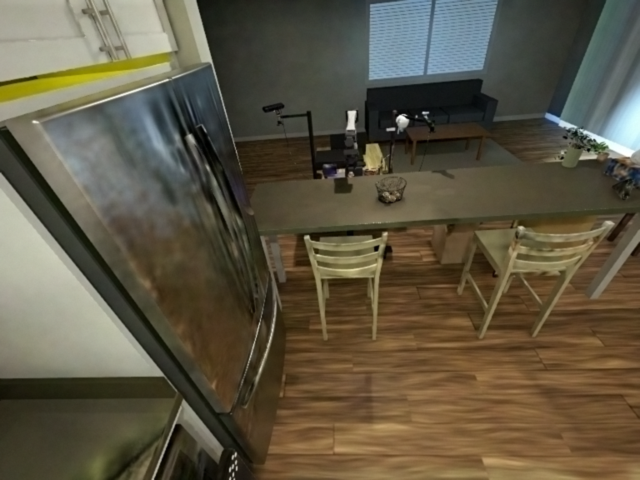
### How far does the camera sit from the point at (222, 256)? Measure in cm. Roughly is fine.
Approx. 106 centimeters

### How far away from the viewer does the potted plant at (594, 148) sit? Measure in cm. Roughly is fine.
Approx. 182 centimeters

### The point at (286, 186) or the point at (405, 408), which one's closer?
The point at (405, 408)

### the depth at the wooden chair at (362, 259)? Measure in cm. Roughly is fine.
Approx. 157 centimeters

